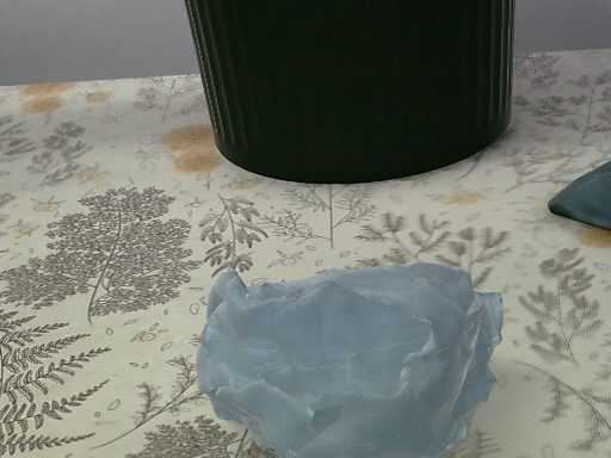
Query: What's the camera depth reading for the light blue crumpled bag at pixel (x=312, y=395)? No need to be exact. Tell me briefly.
Result: 22 inches from the camera.
Query: How far is the surface at (x=79, y=16) beyond the surface at (x=584, y=311) as seen from the camera? No need to be exact. Tell me briefly.
Result: 16 inches, approximately.
Query: What is the distance between the camera and the surface at (x=544, y=12)? No need to be exact. Tell me briefly.
Result: Maybe 41 inches.
Query: Is the surface at (x=35, y=110) nearer than 52 inches to the camera or not? Answer yes or no.
Result: Yes.
Query: How far off is the surface at (x=610, y=112) from the light blue crumpled bag at pixel (x=312, y=395)? No need to be exact. Tell me briefly.
Result: Straight line: 16 inches.
Query: Looking at this photo, what's the depth of the surface at (x=610, y=112)? No need to be exact. Tell me briefly.
Result: 35 inches or so.
Query: Tell me whether the surface at (x=2, y=389) is closer to the camera than the surface at (x=567, y=167). Answer yes or no.
Result: Yes.
